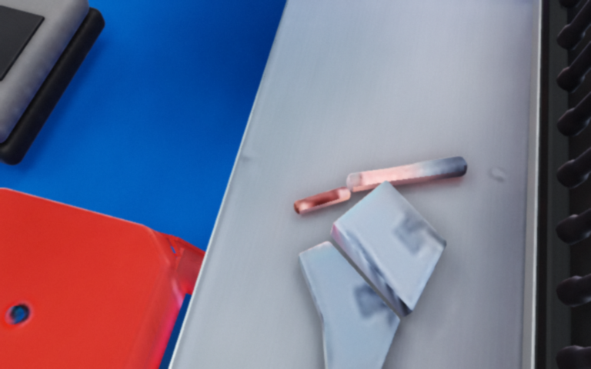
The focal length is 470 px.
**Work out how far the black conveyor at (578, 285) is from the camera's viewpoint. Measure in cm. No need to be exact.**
26

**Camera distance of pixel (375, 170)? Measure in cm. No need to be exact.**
30

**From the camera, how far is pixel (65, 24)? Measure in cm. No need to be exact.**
117

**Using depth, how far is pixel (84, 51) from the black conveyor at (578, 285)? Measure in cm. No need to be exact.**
130

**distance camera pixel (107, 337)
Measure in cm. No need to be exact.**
54

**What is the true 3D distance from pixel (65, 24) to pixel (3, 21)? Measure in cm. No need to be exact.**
14

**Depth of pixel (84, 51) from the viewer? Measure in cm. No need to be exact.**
126

